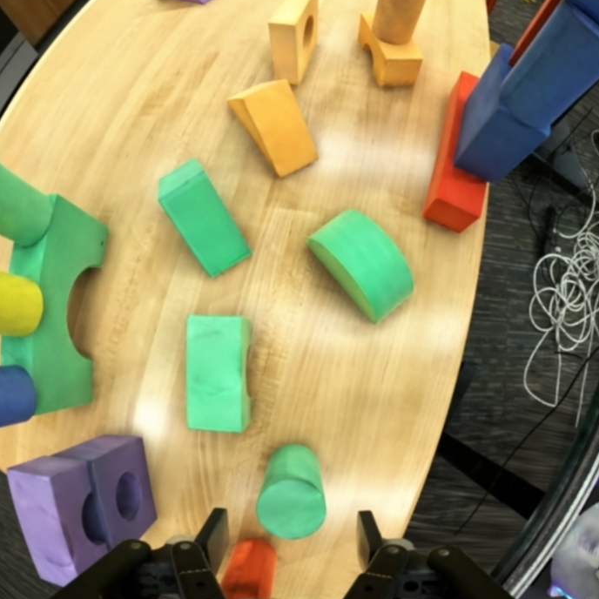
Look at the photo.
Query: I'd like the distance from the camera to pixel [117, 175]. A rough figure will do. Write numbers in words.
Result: Twenty-seven centimetres.
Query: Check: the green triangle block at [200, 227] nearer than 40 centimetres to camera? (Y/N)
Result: Y.
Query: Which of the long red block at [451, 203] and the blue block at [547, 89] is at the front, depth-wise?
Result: The blue block.
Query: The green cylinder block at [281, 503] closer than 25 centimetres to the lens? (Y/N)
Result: Y.
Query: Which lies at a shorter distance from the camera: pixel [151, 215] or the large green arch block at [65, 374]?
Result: The large green arch block at [65, 374].
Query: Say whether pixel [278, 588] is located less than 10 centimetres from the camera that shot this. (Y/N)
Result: N.
